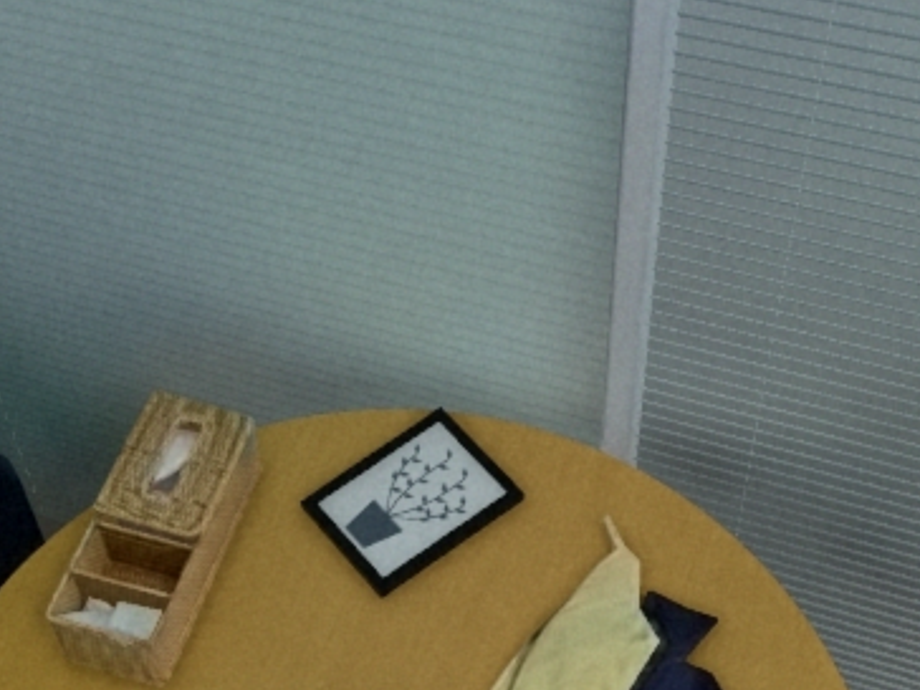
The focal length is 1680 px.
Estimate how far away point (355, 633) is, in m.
1.828
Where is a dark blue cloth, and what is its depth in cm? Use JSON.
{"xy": [671, 683], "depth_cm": 175.1}
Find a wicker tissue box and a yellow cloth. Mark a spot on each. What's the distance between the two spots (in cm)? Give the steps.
Wicker tissue box: at (112, 559), depth: about 188.4 cm
Yellow cloth: at (569, 648), depth: about 177.9 cm
Gap across the image: about 50.7 cm
Depth gap = 188.4 - 177.9 = 10.5 cm
Distance = sqrt(gap across the image^2 + depth gap^2) = sqrt(50.7^2 + 10.5^2) = 51.8 cm
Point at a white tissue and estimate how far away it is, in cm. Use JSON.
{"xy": [125, 617], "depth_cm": 176.7}
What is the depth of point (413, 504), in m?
1.923
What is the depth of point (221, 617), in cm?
185.0
